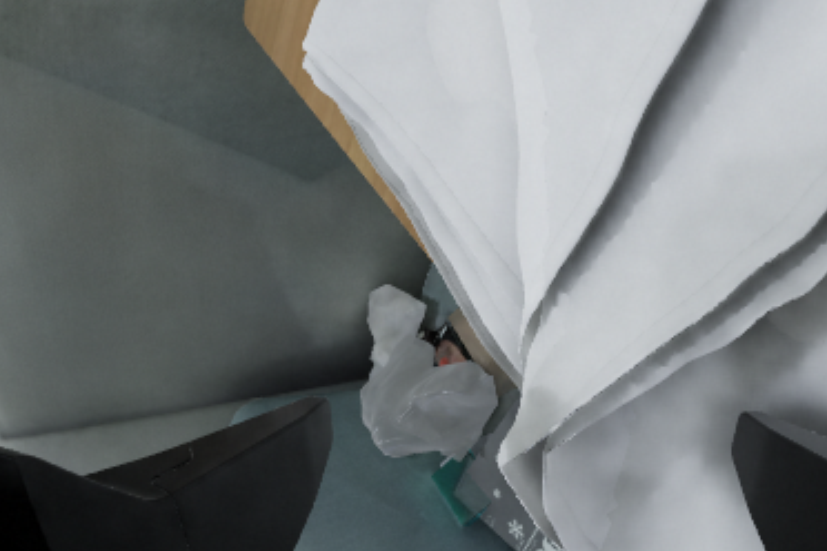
- Gripper frame: the surface at (459, 52)'s up/down offset from the tool axis?
- 0.087 meters up.
- left/right + up/down from the tool axis to the surface at (550, 76)
- 0.003 meters right, then 0.072 meters up.
- In tool terms, how much left/right and up/down until the tool tip points at the surface at (610, 29)?
- 0.016 meters right, then 0.082 meters up.
- Sideways distance, fingertips to the surface at (459, 52)?
- 0.023 meters left.
- What's the distance from my viewpoint to the surface at (550, 76)?
- 0.126 meters.
